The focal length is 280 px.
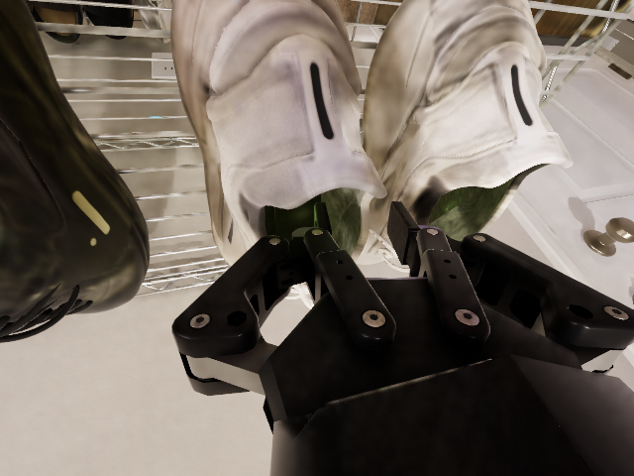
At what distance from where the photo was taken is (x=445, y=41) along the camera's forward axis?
0.141 metres

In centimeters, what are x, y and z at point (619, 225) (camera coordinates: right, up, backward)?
(57.1, 2.3, -52.5)

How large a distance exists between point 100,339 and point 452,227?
1.361ft

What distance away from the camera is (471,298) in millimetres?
81

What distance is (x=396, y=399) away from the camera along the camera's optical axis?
4.1 cm

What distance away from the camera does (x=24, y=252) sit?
0.387 feet

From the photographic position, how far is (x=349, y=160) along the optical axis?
0.102m

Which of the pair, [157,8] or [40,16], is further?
[40,16]

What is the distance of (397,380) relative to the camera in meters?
0.065

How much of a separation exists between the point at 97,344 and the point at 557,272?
44.4cm

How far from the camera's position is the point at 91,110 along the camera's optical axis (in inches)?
21.97

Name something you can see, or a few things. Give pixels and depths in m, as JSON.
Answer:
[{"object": "wire rack", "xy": [595, 12], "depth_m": 0.203}]

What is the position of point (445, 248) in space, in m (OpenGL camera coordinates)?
(0.052, -0.004, -0.113)

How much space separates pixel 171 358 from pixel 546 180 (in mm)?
854

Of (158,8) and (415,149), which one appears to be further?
(158,8)

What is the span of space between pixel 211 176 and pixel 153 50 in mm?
760

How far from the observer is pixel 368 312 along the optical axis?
0.075 m

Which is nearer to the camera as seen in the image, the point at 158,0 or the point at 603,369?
the point at 603,369
